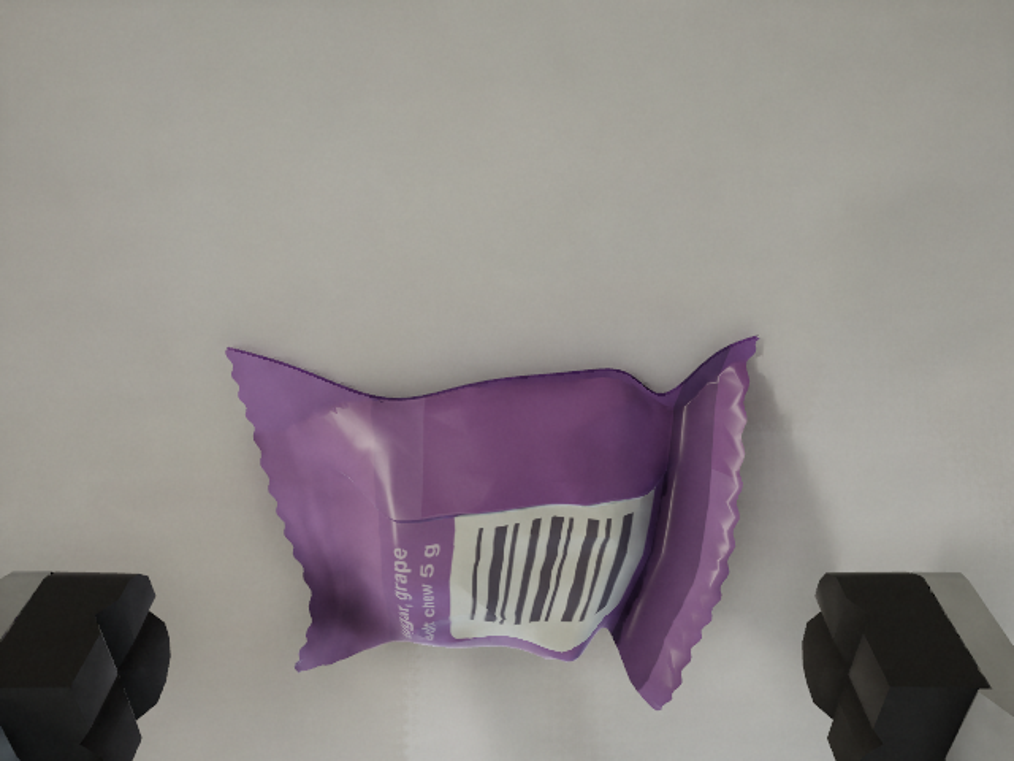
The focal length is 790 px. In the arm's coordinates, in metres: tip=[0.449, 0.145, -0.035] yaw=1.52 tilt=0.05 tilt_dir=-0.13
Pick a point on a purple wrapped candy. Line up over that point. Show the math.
Purple wrapped candy: at (528, 465)
Going straight down, the gripper lands at: (486, 580)
Error right in the picture ≈ 0.005 m
Error up in the picture ≈ 0.012 m
Picture right, in the arm's axes = (cos(yaw), sin(yaw)) = (cos(1.52), sin(1.52)) = (0.051, 0.999)
Picture up, in the arm's axes = (-sin(yaw), cos(yaw)) = (-0.999, 0.051)
Move = error right × picture right + error up × picture up = 0.005 × (0.051, 0.999) + 0.012 × (-0.999, 0.051) = (-0.012, 0.006) m
Target = tip + move = (0.449, 0.145) + (-0.012, 0.006) = (0.437, 0.151) m
Distance to move = √((-0.012)² + 0.006²) = 0.013 m
Lined up already (within 0.02 m)? 0.013 < 0.02, so yes
